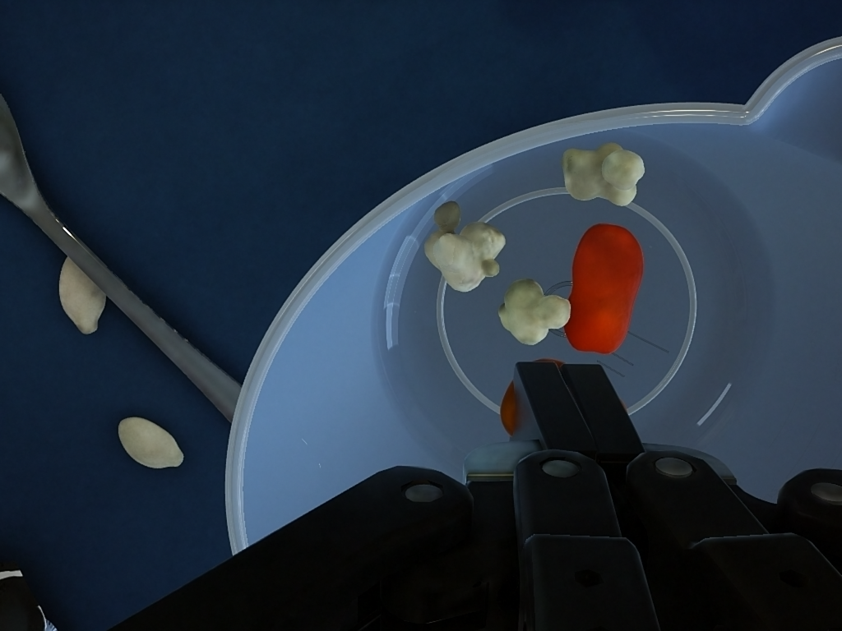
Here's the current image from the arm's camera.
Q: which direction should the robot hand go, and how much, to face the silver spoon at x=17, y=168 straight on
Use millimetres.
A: Left 128 millimeters, up 25 millimeters.
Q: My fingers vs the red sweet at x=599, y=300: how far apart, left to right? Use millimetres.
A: Right 26 millimeters.
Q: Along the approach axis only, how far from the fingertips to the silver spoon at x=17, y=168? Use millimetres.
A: 104 millimeters.
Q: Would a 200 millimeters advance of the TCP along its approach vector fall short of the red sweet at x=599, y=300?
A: No.
